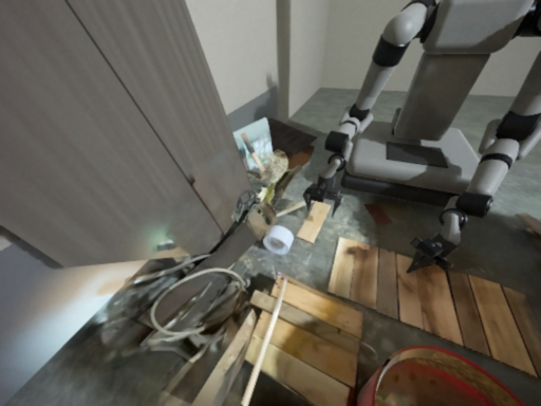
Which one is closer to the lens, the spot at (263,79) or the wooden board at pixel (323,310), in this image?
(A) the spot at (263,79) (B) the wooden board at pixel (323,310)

B

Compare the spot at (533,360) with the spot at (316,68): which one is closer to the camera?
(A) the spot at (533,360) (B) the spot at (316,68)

A

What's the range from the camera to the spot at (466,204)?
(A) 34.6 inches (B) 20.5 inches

B

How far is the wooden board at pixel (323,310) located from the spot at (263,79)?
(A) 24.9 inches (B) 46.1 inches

B

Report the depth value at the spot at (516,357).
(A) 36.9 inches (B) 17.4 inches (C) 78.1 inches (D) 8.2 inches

B

